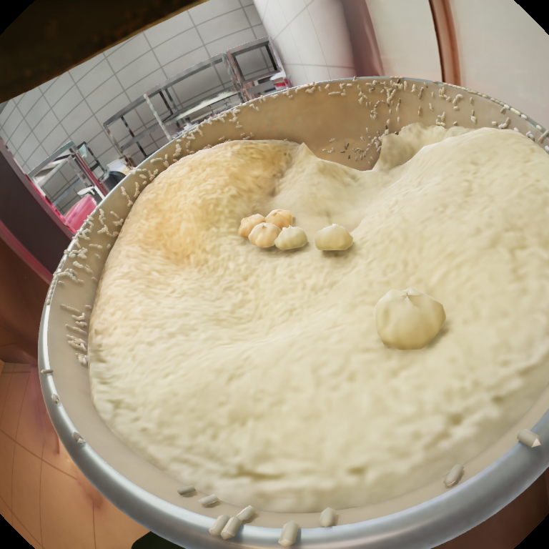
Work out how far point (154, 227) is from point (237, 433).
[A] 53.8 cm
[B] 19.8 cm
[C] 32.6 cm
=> [B]
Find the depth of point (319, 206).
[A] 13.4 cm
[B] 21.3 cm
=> [B]
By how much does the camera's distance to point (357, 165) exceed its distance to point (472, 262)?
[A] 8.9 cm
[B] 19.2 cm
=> [B]
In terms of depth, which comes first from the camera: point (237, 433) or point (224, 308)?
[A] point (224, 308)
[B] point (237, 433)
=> [B]
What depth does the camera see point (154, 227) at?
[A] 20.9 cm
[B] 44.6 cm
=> [A]
